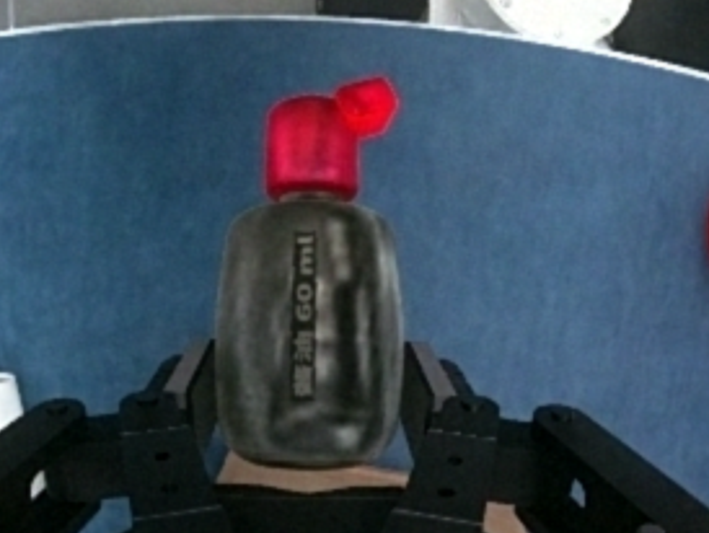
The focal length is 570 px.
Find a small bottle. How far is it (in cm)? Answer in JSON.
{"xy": [332, 410], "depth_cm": 13.6}
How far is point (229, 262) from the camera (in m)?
0.151
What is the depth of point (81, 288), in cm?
38.8
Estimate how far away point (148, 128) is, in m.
0.363
